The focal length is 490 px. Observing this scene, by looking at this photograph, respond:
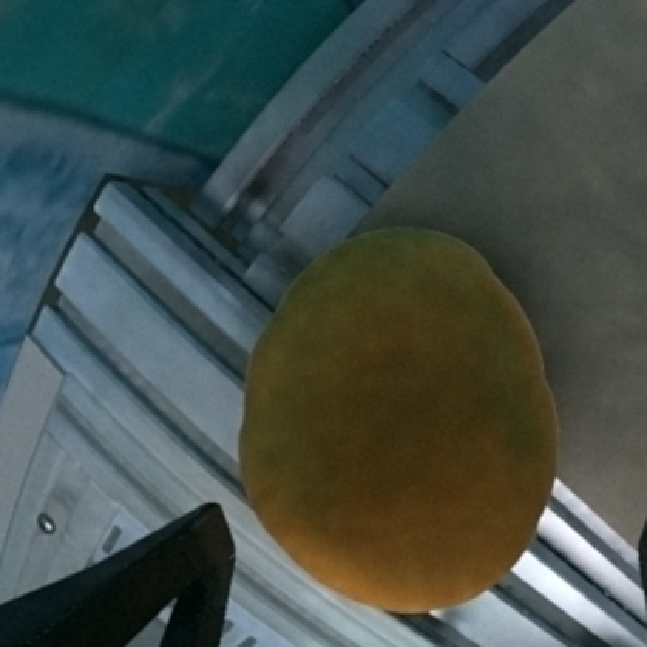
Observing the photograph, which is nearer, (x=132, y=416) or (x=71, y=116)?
(x=71, y=116)

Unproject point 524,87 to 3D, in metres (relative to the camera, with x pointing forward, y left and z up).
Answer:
(0.110, -0.048, 0.062)

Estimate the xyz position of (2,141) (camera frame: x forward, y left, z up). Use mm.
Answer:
(97, 78, 45)

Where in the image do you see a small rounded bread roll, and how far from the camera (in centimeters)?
(365,485), 8.8 centimeters

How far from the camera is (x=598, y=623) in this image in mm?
122

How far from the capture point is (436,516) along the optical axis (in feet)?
0.282

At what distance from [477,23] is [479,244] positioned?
69mm

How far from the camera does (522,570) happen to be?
12.7 cm

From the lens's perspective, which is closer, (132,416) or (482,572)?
(482,572)

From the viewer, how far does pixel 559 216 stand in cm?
11.2

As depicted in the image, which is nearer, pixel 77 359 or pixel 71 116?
pixel 71 116

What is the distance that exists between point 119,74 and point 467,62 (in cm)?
9.5

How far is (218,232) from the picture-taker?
0.952 m

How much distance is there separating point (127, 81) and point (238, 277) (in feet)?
0.230

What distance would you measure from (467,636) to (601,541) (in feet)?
0.189

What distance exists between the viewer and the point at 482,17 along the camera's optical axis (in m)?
0.120

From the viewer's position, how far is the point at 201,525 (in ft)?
0.276

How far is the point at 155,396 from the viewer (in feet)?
0.509
